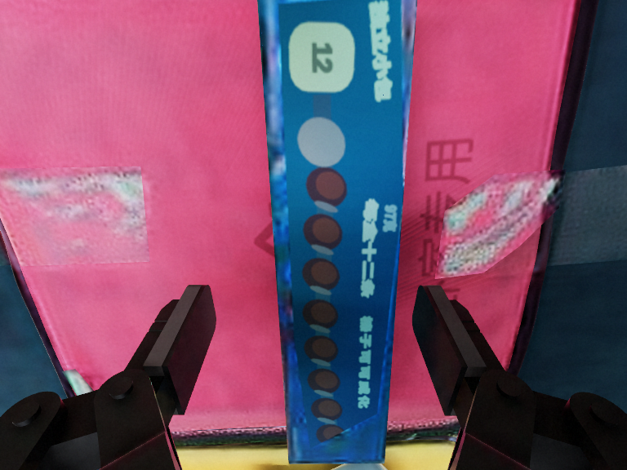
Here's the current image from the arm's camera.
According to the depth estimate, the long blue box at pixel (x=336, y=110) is 10.7 cm from the camera.
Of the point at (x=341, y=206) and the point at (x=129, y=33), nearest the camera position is the point at (x=341, y=206).
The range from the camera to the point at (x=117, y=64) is 14.6 cm.
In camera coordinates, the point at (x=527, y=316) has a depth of 19.0 cm.
